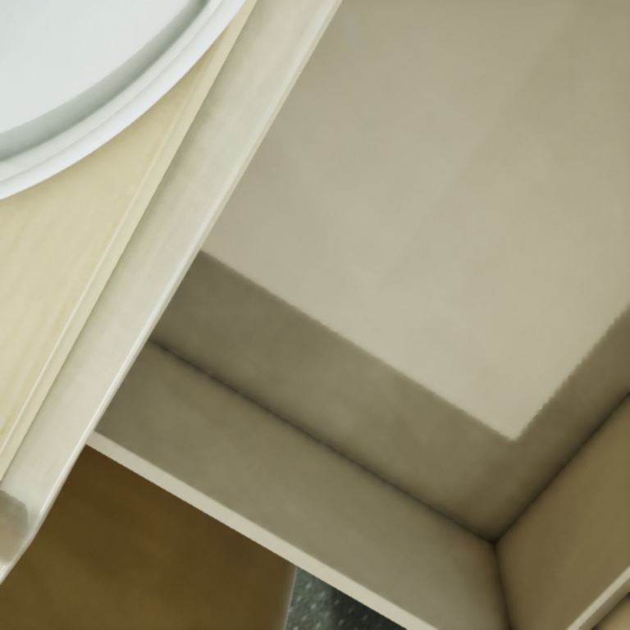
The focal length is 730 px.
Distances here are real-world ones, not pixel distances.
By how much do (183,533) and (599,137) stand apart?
329 millimetres

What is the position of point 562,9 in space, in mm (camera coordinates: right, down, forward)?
(106, -131, 313)

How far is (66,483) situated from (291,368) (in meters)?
0.163

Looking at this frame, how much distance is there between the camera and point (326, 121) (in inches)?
13.37

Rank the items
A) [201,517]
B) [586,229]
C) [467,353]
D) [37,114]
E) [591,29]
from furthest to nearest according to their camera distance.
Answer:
[201,517] → [467,353] → [586,229] → [591,29] → [37,114]

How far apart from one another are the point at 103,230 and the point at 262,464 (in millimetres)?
191

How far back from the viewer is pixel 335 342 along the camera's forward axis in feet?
1.234

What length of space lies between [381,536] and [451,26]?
0.238 m

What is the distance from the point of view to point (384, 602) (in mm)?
316

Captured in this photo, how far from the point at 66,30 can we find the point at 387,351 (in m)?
0.247

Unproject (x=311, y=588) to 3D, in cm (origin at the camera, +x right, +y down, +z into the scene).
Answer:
(-0.6, 41.4, 110.4)

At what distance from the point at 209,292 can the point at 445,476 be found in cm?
16.0

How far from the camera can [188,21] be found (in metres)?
0.158

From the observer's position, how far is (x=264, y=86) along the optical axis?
0.649ft

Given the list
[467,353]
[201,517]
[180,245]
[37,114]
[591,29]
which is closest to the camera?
[37,114]

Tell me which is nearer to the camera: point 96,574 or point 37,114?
point 37,114

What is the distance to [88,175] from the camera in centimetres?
17.9

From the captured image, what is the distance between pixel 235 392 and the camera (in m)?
0.391

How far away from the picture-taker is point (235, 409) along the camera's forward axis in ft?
1.235

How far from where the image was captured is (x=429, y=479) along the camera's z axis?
39.7 cm

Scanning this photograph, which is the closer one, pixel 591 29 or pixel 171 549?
pixel 591 29

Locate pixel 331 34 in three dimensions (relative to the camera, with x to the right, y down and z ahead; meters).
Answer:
(0.008, -0.125, 0.327)

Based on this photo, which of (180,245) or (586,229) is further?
(586,229)
